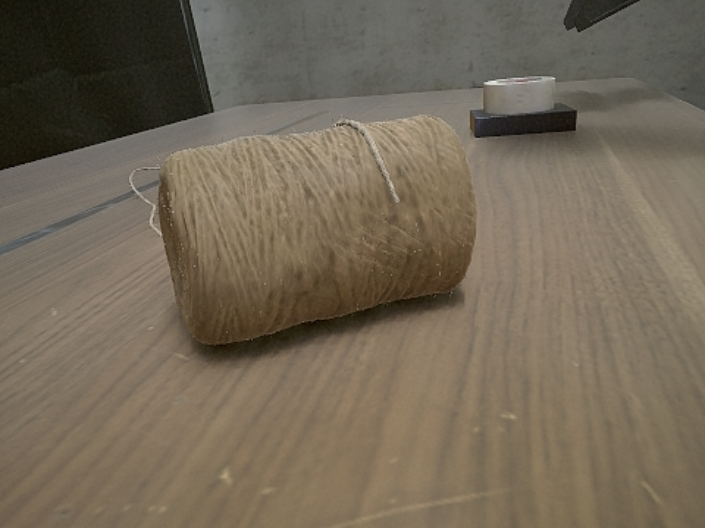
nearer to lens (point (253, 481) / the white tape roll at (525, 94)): point (253, 481)
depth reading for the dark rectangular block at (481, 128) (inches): 21
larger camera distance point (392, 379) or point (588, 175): point (588, 175)
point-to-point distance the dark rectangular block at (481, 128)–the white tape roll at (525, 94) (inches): 2
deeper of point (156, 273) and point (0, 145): point (0, 145)
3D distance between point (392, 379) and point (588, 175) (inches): 11
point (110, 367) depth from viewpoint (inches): 7
